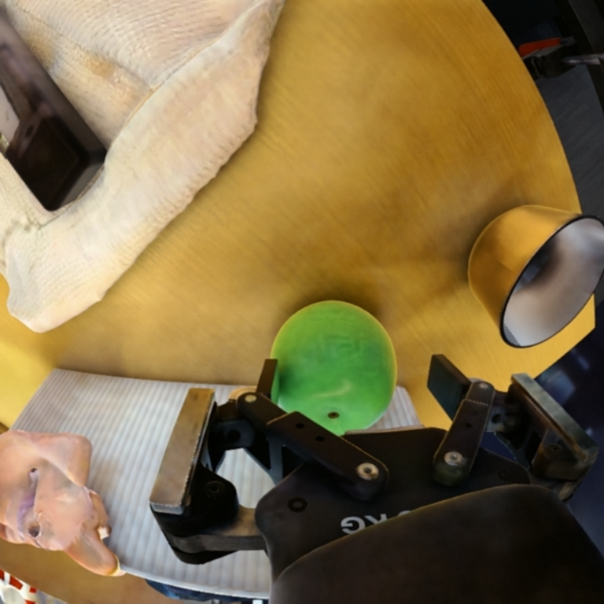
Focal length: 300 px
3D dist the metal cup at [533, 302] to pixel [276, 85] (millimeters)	207
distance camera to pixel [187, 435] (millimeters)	82
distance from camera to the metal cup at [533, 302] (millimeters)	160
